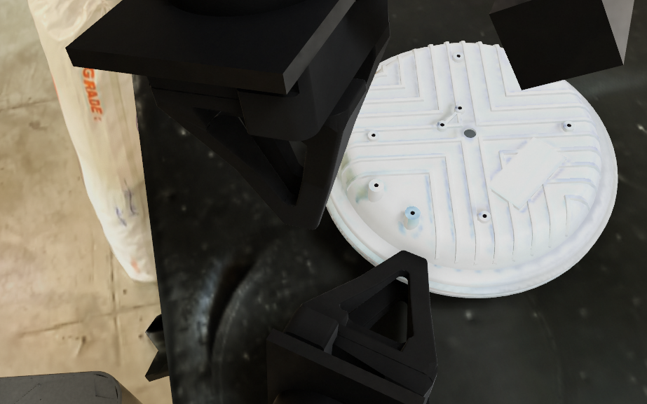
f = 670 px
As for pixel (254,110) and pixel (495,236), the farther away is pixel (495,236).
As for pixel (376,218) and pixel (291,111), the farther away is pixel (376,218).
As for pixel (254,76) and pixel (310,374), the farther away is pixel (310,374).
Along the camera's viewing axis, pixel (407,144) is 14.3 inches out.
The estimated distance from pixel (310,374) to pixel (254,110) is 5.1 inches.
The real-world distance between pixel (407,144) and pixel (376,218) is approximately 1.8 inches.
